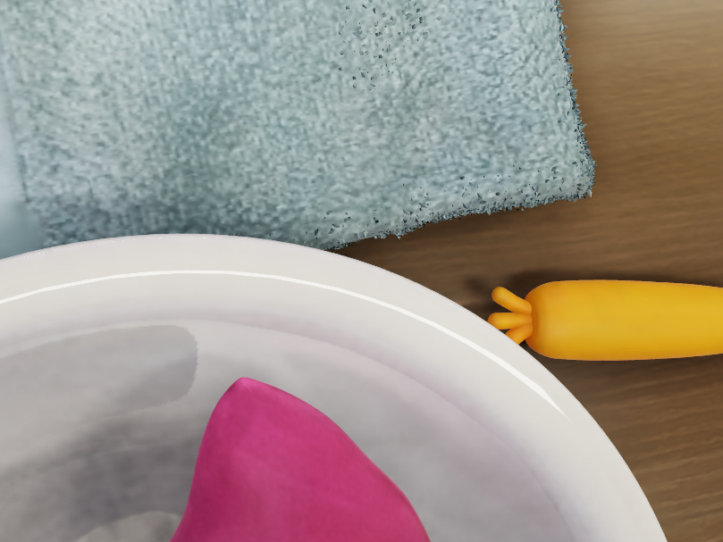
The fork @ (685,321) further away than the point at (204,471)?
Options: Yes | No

Yes

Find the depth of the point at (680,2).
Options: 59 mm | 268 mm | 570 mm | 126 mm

268 mm

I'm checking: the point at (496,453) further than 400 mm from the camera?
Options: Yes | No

No

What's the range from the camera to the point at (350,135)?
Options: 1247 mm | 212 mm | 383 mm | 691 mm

212 mm

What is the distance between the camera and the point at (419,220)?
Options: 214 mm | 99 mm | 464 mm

214 mm

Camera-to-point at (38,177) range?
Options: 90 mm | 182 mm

182 mm

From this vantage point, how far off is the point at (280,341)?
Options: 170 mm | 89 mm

170 mm

